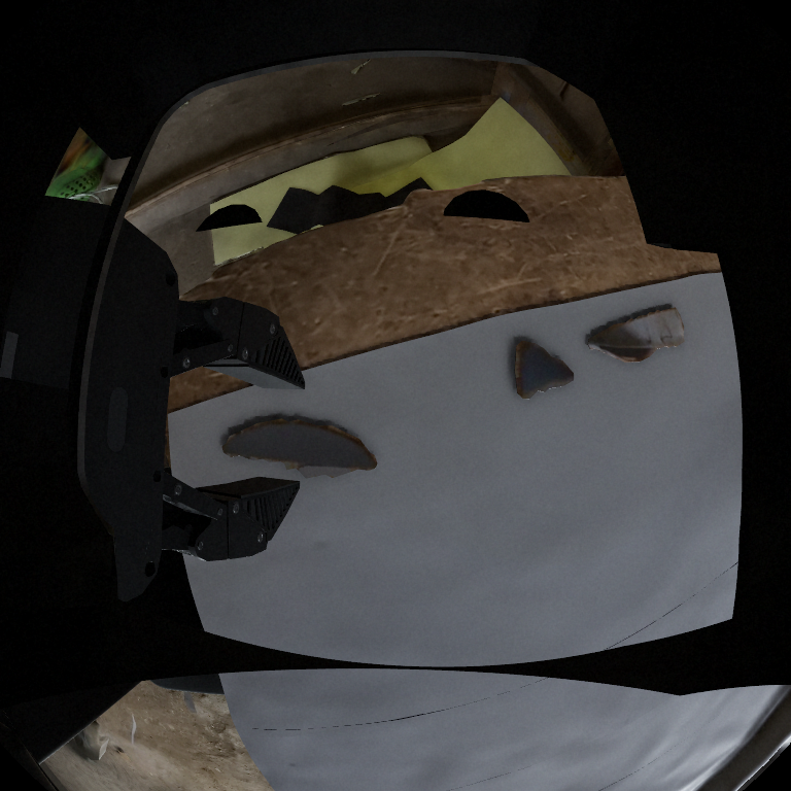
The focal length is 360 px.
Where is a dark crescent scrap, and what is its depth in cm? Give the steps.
Pixel: (312, 442)
Endpoints: (297, 469), (306, 422)
Size in pixels = sqrt((306 - 297)^2 + (469 - 422)^2) = 48 px
True size ≈ 3.4 cm
Distance from the camera = focal length * true size / size in pixels = 360 * 3.4 / 48 = 25.5 cm
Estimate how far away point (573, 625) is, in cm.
22.5
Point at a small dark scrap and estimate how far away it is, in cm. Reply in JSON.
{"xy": [529, 359], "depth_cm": 25.0}
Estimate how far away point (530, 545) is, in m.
0.235
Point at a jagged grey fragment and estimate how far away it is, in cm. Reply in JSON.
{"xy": [642, 330], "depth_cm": 25.2}
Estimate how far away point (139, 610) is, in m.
0.014
